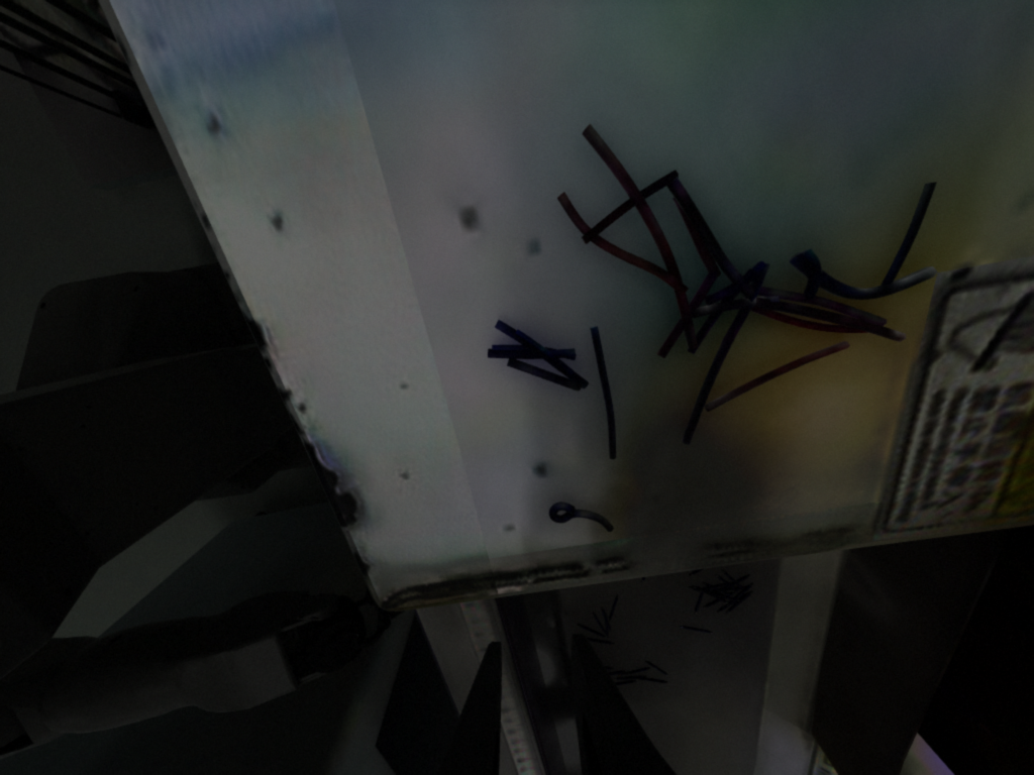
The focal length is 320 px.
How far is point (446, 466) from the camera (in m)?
0.096
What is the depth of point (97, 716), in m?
0.367
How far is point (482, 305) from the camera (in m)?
0.080
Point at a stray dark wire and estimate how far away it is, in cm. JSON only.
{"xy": [606, 382], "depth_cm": 8.4}
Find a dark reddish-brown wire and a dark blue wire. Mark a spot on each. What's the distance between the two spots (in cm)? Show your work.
Dark reddish-brown wire: at (623, 176), depth ≈ 6.8 cm
Dark blue wire: at (831, 284), depth ≈ 7.5 cm
Offset in the image plane ≈ 5.6 cm
Depth offset = 7.5 - 6.8 = 0.7 cm
Straight-line distance = √(offset in the image plane² + depth offset²) = √(5.6² + 0.7²) = 5.6 cm
